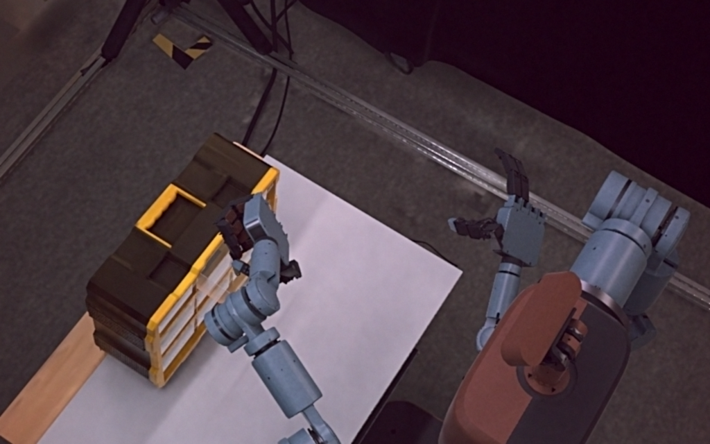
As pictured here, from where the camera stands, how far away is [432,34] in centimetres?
345.0

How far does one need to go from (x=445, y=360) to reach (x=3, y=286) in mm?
1152

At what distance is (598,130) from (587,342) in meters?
1.74

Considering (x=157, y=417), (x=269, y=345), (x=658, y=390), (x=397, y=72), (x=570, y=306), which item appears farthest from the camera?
(x=397, y=72)

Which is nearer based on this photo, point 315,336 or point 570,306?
point 570,306

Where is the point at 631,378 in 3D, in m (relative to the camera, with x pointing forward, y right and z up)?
(3.174, 0.724, -0.409)

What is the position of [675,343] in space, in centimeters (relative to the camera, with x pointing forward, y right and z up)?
(323.4, 85.4, -32.4)

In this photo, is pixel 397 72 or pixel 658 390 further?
pixel 397 72

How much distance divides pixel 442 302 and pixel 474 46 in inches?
43.67

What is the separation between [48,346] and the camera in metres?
3.05

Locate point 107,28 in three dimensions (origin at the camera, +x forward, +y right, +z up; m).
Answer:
(3.522, -0.719, 0.560)

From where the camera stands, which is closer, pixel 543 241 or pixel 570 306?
pixel 570 306

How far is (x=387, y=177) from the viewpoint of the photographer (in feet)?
11.10

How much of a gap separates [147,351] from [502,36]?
60.60 inches

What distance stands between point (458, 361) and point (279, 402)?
1354 mm

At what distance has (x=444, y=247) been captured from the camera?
10.824ft

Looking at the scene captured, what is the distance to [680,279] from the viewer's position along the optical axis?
10.718 ft

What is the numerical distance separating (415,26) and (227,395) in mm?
1413

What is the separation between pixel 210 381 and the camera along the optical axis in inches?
94.66

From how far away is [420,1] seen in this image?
10.864 feet

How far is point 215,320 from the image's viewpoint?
1.86 m

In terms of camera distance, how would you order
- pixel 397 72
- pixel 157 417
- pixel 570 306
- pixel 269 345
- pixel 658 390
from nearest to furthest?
pixel 570 306 → pixel 269 345 → pixel 157 417 → pixel 658 390 → pixel 397 72

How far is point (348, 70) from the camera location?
11.617ft
